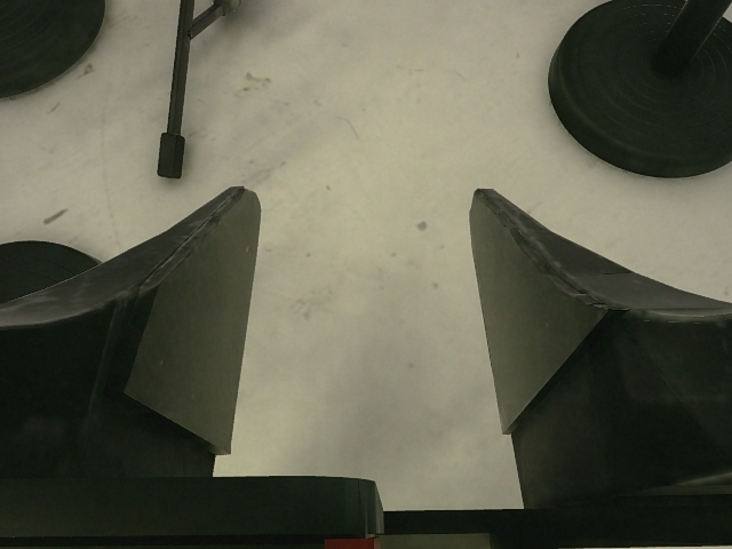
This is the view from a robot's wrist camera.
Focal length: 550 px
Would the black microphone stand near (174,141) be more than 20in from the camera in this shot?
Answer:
no
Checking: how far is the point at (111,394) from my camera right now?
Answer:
about 0.076m
